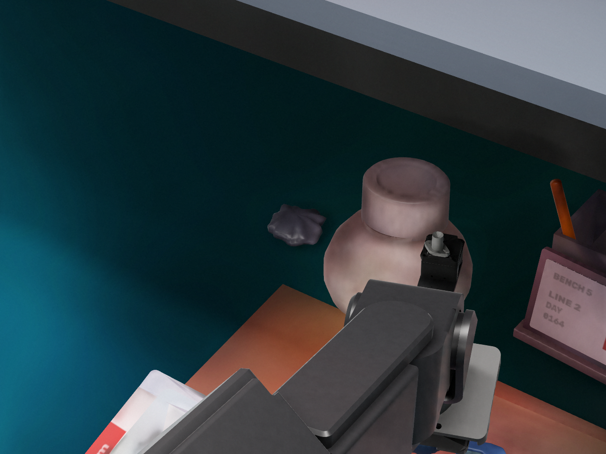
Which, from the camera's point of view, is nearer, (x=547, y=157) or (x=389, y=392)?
(x=389, y=392)

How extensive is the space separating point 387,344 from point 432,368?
3.7cm

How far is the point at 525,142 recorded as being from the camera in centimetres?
144.1

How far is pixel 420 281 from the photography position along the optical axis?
1014 millimetres

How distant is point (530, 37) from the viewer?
807 millimetres

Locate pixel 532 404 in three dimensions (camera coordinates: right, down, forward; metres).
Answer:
(0.181, 0.139, 1.175)

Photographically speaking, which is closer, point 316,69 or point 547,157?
point 547,157

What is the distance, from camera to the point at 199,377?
1198 mm

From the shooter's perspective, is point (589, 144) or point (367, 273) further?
point (589, 144)

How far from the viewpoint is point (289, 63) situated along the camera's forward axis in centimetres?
156.8

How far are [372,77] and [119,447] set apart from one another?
0.583m

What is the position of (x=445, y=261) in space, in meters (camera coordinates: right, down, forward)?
(0.096, 0.023, 1.005)

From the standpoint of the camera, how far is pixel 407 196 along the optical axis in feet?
3.963

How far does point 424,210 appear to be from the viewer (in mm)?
1206

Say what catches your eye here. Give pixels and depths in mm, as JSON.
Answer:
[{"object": "orange-brown rod", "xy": [560, 194], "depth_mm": 1172}]

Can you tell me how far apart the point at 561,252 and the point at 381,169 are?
16.3 cm

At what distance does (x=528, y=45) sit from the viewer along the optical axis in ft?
2.628

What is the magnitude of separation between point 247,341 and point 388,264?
0.133 metres
